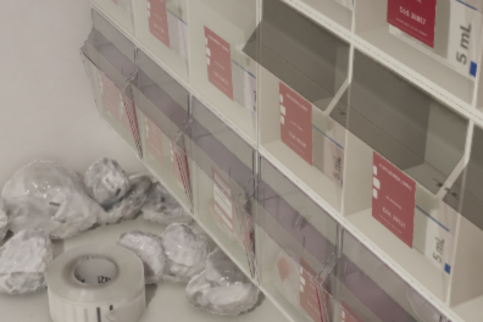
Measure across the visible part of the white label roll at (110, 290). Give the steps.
Real size ≈ 15.9 cm
Endpoints: (47, 290), (145, 290)
Size in pixels = 145 - 47 = 98 px
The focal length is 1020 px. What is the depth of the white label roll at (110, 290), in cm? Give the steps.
Distance = focal length · real size / size in pixels = 1020 · 15.9 / 98 = 165.5 cm
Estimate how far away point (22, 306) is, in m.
1.74
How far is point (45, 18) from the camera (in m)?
1.86
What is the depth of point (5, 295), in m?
1.76
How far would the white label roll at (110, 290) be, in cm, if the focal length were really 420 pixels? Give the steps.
Distance = focal length · real size / size in pixels = 420 · 15.9 / 98 = 68.1 cm
